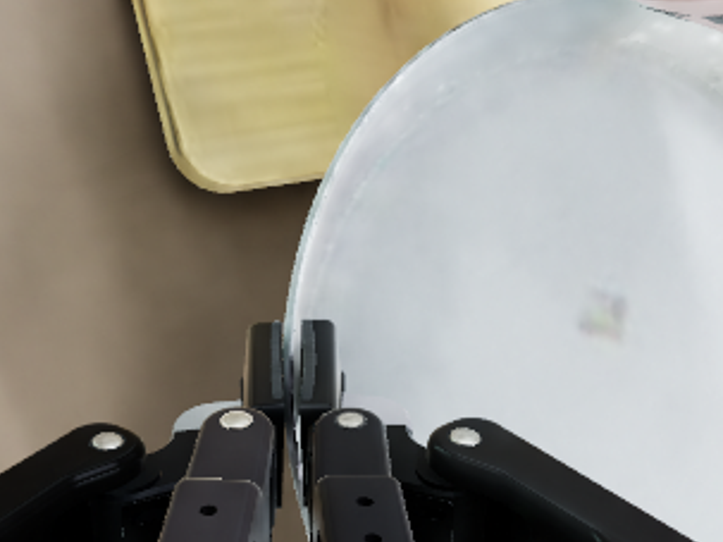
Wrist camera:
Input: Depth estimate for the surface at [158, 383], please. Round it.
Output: I'd estimate 28 centimetres.
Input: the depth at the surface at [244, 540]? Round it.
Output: It's 14 centimetres away.
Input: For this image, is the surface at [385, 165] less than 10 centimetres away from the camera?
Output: no
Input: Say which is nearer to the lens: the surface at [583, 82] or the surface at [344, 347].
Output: The surface at [344, 347] is closer.
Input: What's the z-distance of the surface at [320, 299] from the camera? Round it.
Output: The camera is 23 centimetres from the surface at [320, 299].
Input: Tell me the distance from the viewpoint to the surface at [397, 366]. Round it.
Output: Approximately 24 centimetres.
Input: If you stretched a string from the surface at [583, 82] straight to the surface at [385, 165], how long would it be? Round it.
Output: I get 6 centimetres.
